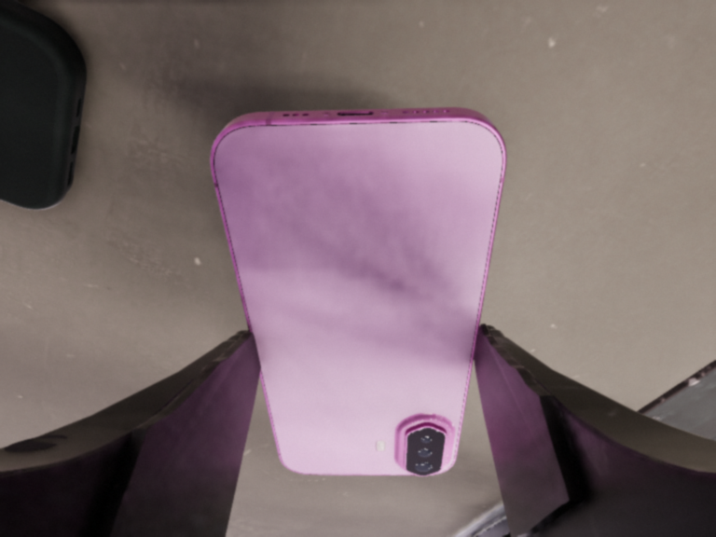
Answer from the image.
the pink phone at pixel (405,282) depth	12.6 centimetres
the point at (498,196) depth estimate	11.0 centimetres
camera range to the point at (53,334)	24.9 centimetres
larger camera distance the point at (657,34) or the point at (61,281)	the point at (61,281)
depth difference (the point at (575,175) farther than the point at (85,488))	11.5 centimetres
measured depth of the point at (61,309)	23.6 centimetres
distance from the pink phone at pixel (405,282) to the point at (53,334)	22.3 centimetres
